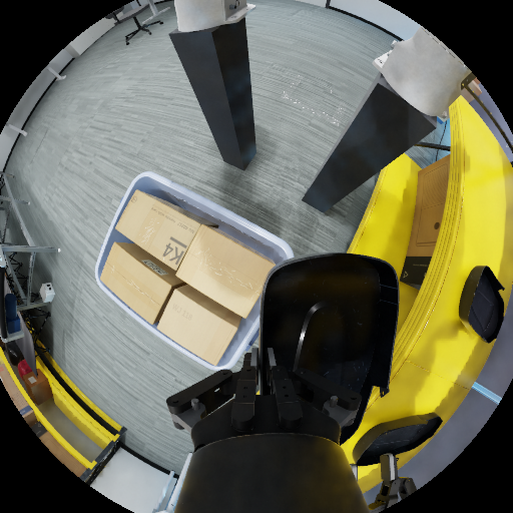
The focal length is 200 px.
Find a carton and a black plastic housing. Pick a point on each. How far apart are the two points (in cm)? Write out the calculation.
Carton: pixel (215, 272), depth: about 51.0 cm
Black plastic housing: pixel (470, 296), depth: about 22.1 cm
Difference in the image plane: about 55.0 cm
Depth difference = 51.0 - 22.1 = 28.9 cm
Straight-line distance = sqrt(difference in the image plane^2 + depth difference^2) = sqrt(55.0^2 + 28.9^2) = 62.1 cm
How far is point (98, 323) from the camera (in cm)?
107.6
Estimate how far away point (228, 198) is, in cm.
104.0
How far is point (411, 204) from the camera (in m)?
0.78
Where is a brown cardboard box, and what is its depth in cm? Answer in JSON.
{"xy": [174, 239], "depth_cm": 51.9}
